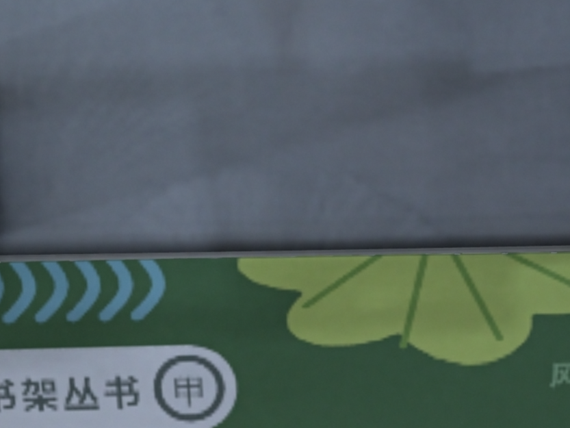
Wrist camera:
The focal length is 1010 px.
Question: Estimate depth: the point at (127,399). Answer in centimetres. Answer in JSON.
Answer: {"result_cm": 12.9}

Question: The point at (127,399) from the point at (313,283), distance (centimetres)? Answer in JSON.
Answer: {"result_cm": 2.8}

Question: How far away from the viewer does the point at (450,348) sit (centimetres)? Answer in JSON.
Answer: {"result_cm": 12.5}

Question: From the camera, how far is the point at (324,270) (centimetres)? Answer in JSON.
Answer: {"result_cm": 12.4}

